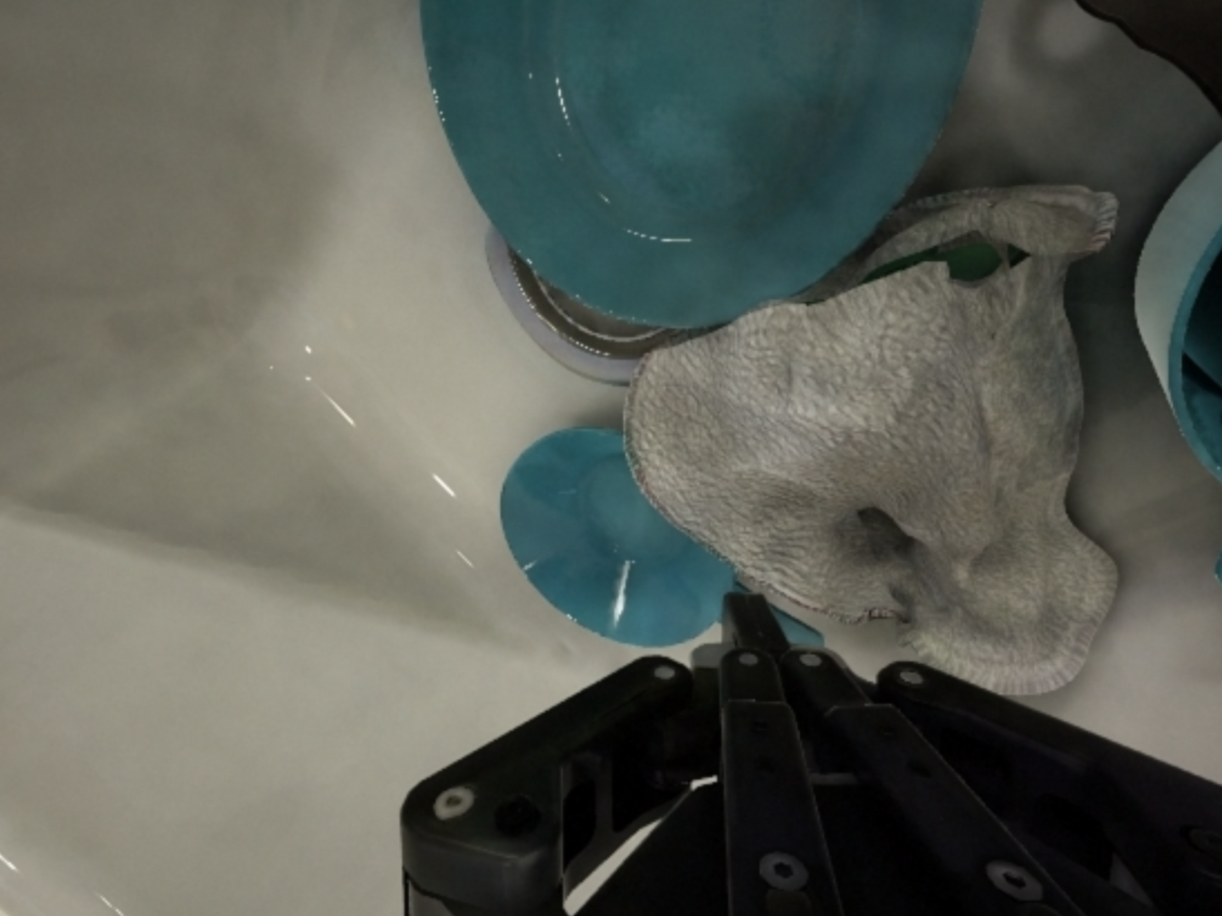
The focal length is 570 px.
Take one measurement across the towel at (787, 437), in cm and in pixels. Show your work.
True size ≈ 13.2 cm
Edge pixels: (623, 436), (1078, 439)
Size in pixels = √((1078 − 623)² + (439 − 436)²) = 455 px
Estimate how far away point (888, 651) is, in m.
0.23
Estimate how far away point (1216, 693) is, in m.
0.15
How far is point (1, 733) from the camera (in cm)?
17.2
